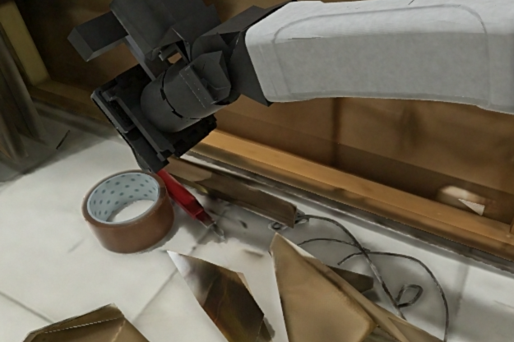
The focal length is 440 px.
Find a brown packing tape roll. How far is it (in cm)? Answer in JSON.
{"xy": [95, 203], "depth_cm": 56.2}
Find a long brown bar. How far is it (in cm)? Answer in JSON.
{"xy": [199, 174], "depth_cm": 62.5}
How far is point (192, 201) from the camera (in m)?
0.590
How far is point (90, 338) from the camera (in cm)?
46.9
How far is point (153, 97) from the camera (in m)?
0.420
